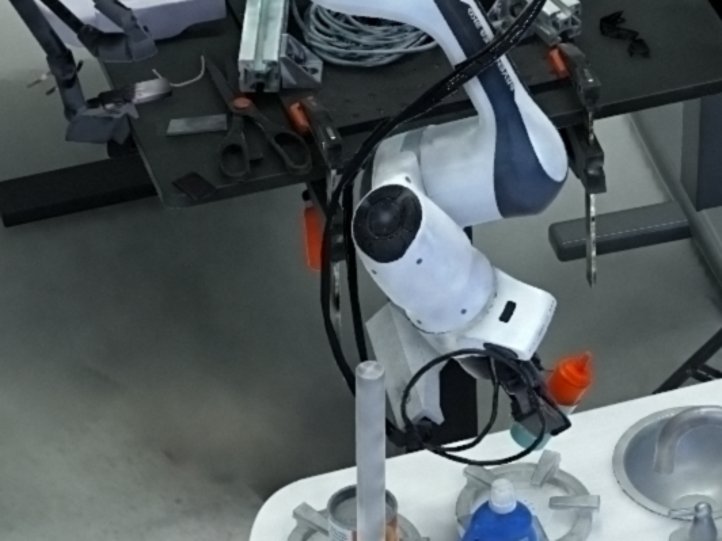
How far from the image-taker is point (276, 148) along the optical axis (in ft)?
12.64

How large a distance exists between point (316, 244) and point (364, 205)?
41.2cm

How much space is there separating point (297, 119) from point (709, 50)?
42.2cm

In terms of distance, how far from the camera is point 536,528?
3.78 m

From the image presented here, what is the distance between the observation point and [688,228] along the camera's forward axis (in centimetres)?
485.6

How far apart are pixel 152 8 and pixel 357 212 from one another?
0.52m

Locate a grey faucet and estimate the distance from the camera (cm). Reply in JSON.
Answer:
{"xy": [702, 416], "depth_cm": 368.8}

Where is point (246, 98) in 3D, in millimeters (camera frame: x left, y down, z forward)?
(111, -167, 3926)

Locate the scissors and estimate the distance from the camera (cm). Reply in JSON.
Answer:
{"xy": [235, 101], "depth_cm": 391.1}

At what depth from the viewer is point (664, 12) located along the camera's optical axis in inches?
158.55

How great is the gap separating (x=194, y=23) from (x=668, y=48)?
18.65 inches

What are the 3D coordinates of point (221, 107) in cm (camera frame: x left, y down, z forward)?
(13.5, -15.8, 392.7)

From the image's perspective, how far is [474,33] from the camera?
355.2 cm

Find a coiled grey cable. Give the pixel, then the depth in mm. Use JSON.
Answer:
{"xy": [373, 35], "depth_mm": 3966}

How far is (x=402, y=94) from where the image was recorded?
3914mm

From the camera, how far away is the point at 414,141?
3.62 metres

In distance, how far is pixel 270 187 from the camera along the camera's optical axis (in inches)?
151.43
